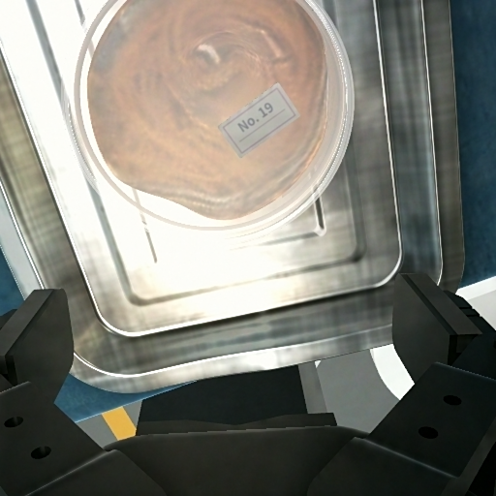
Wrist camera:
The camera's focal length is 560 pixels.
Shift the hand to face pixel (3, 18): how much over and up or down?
Left: 3.3 inches; up: 3.1 inches.
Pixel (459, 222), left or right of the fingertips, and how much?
Right: 3.8 inches.
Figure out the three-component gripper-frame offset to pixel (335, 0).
Right: 1.6 inches; up: 3.3 inches; forward: 3.4 inches.
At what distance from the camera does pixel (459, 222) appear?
9.2 inches.
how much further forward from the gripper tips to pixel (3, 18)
3.4 inches.
